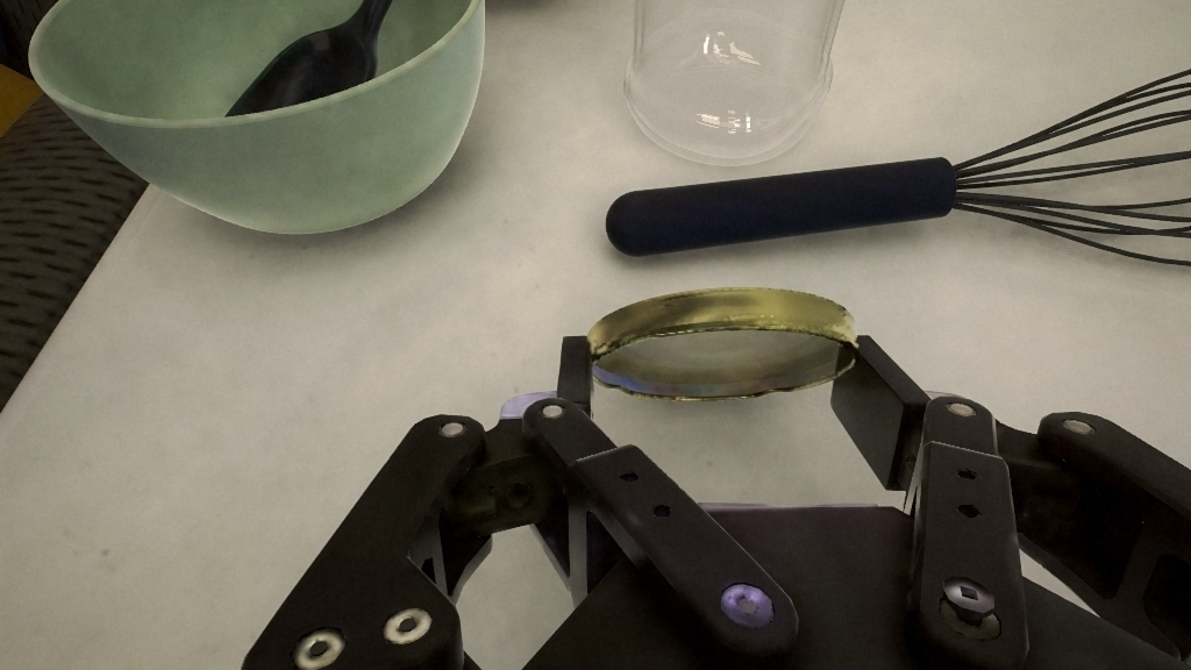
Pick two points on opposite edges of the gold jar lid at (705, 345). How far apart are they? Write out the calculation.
Real size ≈ 5.9 cm
Opposite edges: (591, 355), (857, 333)
Apparent size = sqrt((857 - 591)^2 + (355 - 333)^2) = 267 px
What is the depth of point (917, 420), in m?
0.129
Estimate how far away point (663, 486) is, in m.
0.093
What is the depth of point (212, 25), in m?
0.272
